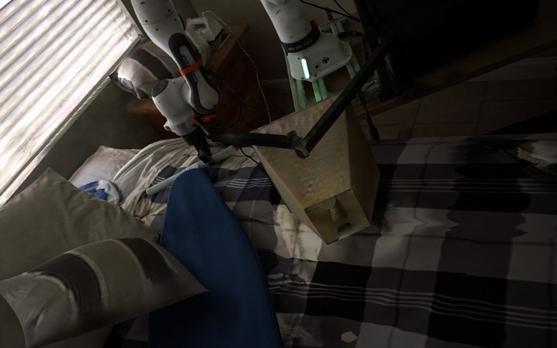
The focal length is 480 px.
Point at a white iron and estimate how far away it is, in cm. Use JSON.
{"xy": [216, 29], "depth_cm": 245.8}
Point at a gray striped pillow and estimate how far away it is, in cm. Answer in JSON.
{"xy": [78, 298], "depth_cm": 100.6}
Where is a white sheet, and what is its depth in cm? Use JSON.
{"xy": [137, 170], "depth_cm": 184.4}
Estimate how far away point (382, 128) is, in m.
2.50
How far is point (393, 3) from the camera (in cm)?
151.3
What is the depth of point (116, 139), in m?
2.40
